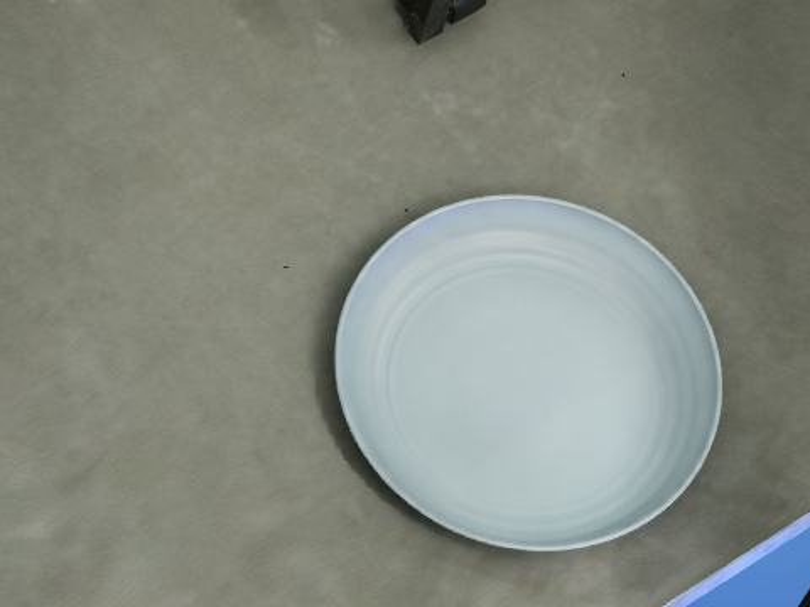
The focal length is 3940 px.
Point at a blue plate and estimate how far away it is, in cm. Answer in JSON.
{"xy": [549, 424], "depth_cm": 197.0}
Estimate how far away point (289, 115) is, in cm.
202.7
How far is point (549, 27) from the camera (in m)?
2.077
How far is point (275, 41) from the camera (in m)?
2.045
